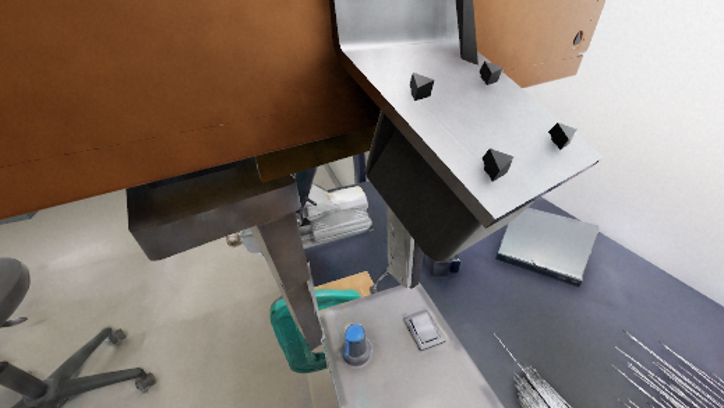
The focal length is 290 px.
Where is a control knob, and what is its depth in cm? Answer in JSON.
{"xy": [360, 345], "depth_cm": 13.7}
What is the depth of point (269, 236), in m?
0.065
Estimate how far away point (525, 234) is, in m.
0.359
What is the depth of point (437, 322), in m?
0.161
